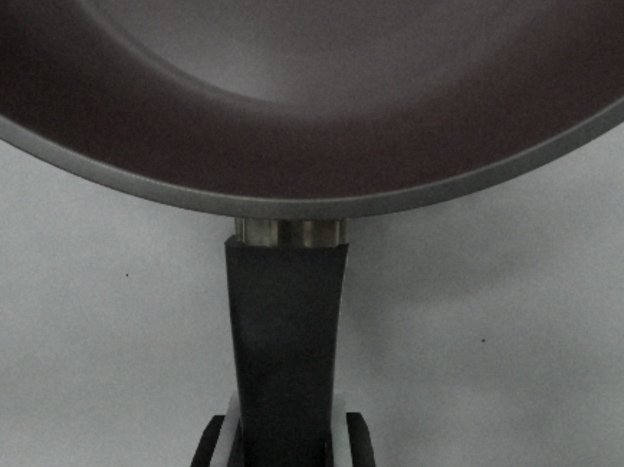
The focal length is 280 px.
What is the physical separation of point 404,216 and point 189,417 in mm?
180

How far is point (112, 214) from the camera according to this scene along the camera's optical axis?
0.14 metres

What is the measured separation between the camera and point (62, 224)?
14.6 cm

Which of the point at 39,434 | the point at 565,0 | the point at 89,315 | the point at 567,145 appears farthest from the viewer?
the point at 39,434

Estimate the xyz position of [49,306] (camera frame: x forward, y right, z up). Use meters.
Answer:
(0.159, -0.146, -0.039)

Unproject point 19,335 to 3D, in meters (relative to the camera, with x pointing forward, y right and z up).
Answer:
(0.164, -0.166, -0.056)

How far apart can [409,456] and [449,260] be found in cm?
13.9

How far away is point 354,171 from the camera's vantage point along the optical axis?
0.10 metres

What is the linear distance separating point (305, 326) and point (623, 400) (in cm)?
24.4

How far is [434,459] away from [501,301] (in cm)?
11.9

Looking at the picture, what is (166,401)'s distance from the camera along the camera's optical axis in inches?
7.11

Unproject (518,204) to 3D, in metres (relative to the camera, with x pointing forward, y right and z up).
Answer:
(0.149, 0.111, 0.017)

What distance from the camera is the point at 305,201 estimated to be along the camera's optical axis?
0.08 meters

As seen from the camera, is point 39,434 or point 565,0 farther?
point 39,434

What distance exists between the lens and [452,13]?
0.11 metres

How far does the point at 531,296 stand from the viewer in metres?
0.17

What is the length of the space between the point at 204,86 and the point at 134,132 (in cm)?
3.9

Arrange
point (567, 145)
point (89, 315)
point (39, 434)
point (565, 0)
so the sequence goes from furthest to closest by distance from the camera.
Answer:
point (39, 434)
point (89, 315)
point (565, 0)
point (567, 145)

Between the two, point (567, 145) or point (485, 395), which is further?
point (485, 395)

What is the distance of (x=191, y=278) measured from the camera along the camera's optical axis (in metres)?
0.16

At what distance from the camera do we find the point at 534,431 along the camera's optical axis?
19.6cm

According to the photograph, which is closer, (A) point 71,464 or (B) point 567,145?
(B) point 567,145

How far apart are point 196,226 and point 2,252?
0.341 feet
